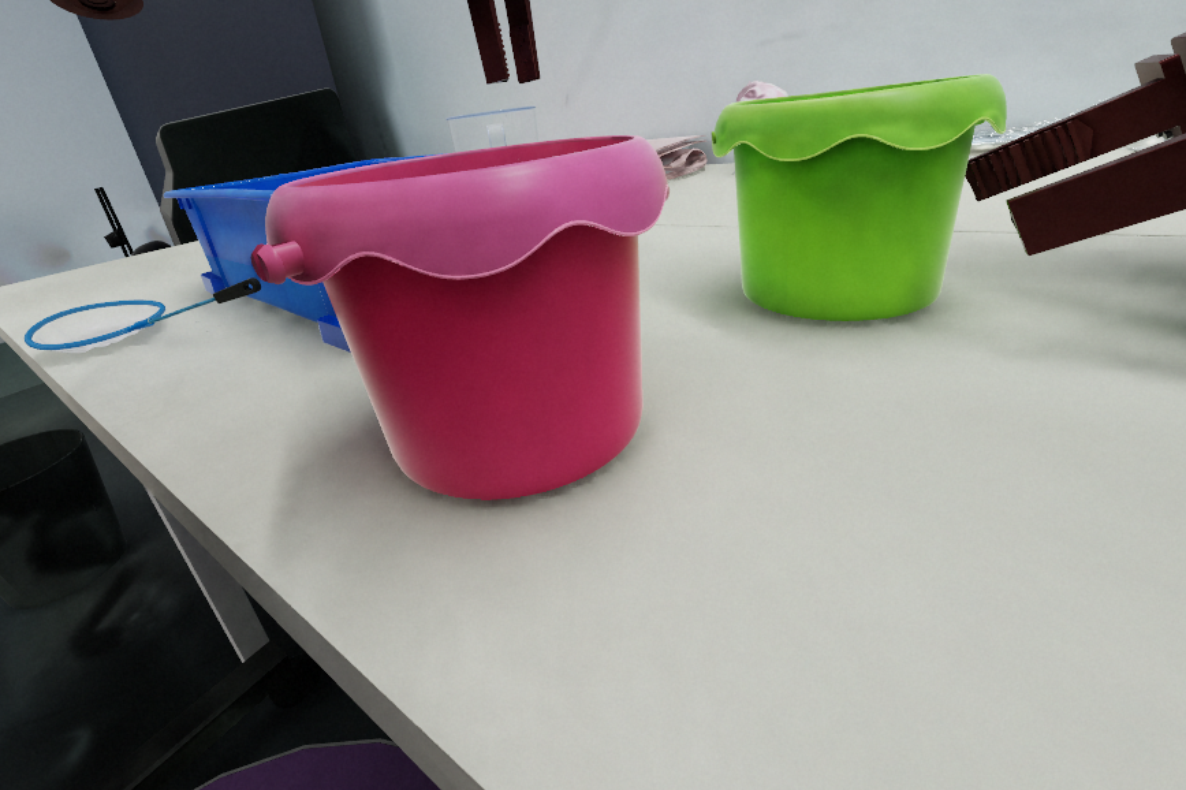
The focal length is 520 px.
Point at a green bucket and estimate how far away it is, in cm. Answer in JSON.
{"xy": [875, 234], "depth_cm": 21.8}
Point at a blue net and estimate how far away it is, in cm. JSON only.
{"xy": [90, 328], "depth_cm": 37.0}
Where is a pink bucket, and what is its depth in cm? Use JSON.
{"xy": [448, 283], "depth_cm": 12.3}
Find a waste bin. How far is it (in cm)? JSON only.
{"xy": [22, 539], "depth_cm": 103.4}
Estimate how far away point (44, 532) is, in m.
1.056
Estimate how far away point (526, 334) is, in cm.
13.2
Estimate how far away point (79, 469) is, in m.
1.113
